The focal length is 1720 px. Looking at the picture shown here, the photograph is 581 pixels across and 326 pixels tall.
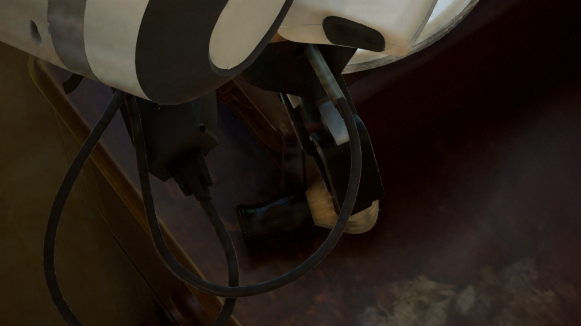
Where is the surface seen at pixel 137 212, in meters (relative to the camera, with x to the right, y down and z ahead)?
(-0.118, 0.038, 1.324)

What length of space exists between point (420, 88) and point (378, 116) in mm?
39

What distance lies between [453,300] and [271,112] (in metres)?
0.198

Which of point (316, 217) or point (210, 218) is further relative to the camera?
point (316, 217)

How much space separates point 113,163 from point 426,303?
270 millimetres

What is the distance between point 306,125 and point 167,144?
0.380 m

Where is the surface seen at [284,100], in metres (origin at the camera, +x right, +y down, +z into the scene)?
(-0.003, -0.034, 0.939)

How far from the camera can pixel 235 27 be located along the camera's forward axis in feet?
2.437

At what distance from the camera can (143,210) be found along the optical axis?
1320 millimetres

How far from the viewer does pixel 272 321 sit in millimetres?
1266

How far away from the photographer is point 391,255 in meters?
1.288

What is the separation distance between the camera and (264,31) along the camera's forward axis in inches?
30.15

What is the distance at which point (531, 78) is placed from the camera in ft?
4.462

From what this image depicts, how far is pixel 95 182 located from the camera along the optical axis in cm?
150.6

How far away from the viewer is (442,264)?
1283 millimetres

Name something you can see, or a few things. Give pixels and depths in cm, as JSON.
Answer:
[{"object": "brush", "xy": [272, 225], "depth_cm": 127.1}]

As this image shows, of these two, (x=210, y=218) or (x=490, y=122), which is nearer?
(x=210, y=218)
